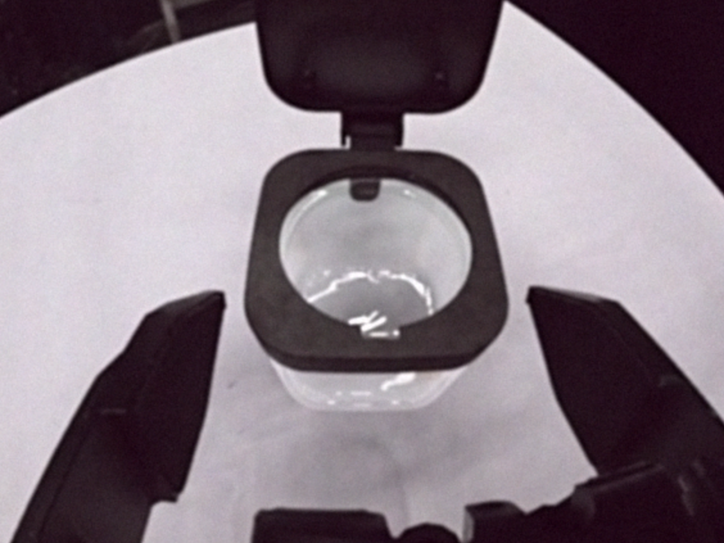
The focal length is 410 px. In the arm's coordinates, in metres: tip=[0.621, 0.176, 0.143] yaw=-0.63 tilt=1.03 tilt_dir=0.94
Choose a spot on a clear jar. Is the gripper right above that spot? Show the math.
Clear jar: pixel (383, 263)
Spot straight below the gripper: (369, 373)
Error right in the picture: about 0.008 m
Error up in the picture: about 0.054 m
Picture right, in the arm's axes = (cos(yaw), sin(yaw)) = (cos(-0.63), sin(-0.63)) = (0.808, -0.589)
Picture up, in the arm's axes = (-sin(yaw), cos(yaw)) = (0.589, 0.808)
Move = error right * picture right + error up * picture up = 0.008 * (0.808, -0.589) + 0.054 * (0.589, 0.808) = (0.038, 0.039) m
New position = tip + move = (0.621, 0.176) + (0.038, 0.039) = (0.659, 0.215) m
Length of the move = sqrt(0.038^2 + 0.039^2) = 0.054 m
Lined up (within 0.02 m)? 0.054 >= 0.02, so no
